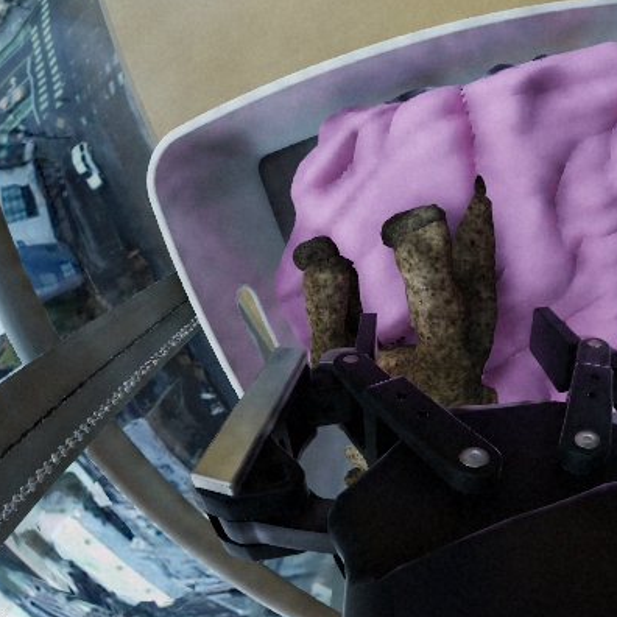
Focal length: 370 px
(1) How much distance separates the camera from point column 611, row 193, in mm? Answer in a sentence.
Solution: Measured from the camera, point column 611, row 193 is 128 millimetres away.
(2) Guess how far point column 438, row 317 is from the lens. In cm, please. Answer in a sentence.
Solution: The depth of point column 438, row 317 is 14 centimetres.
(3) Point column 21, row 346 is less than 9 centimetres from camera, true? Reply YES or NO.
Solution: NO
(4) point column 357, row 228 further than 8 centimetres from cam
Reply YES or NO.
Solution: YES
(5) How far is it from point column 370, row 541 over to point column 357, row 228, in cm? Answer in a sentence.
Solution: The distance of point column 370, row 541 from point column 357, row 228 is about 13 centimetres.
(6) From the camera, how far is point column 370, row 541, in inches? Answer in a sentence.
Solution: Point column 370, row 541 appears at a camera distance of 2 inches.
